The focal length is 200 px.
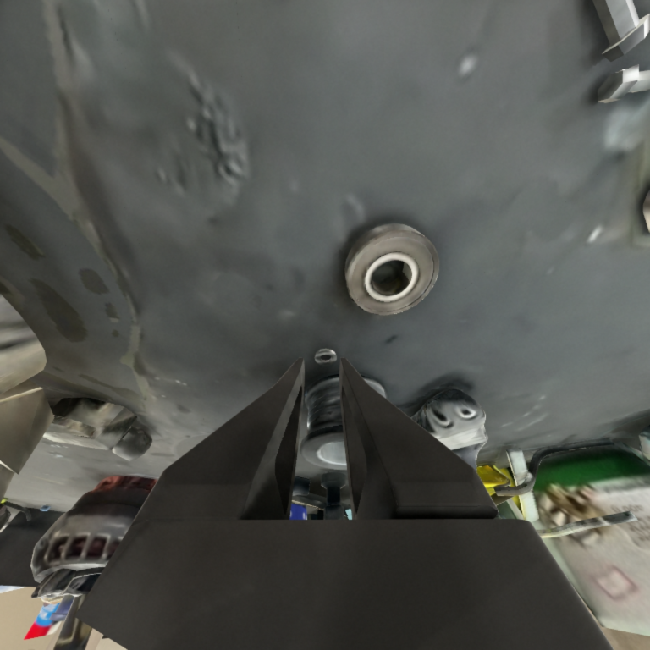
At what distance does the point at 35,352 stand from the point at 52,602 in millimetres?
986

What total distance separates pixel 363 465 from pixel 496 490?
0.651 feet

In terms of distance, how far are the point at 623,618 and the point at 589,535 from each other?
0.144ft

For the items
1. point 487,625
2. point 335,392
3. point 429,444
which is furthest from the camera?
point 335,392

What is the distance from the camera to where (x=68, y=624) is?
1.097ft

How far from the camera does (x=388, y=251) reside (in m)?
0.07

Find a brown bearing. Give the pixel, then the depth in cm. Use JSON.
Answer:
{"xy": [393, 246], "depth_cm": 7.1}

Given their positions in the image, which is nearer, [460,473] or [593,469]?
[460,473]

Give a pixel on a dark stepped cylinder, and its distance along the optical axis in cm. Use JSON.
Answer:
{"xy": [338, 480], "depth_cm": 24.0}

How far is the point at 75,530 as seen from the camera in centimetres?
21.7

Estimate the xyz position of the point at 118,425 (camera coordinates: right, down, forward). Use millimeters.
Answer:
(-155, 75, 153)

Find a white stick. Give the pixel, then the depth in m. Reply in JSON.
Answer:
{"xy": [519, 478], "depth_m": 0.190}

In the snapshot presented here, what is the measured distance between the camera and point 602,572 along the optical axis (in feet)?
0.53

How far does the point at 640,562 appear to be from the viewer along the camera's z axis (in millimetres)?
154

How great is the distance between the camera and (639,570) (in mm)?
153

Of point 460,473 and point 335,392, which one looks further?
point 335,392

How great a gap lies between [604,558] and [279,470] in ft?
0.95

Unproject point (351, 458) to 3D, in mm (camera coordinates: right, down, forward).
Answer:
(11, 56, 86)

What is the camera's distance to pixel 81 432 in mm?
132

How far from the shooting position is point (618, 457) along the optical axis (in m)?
0.18
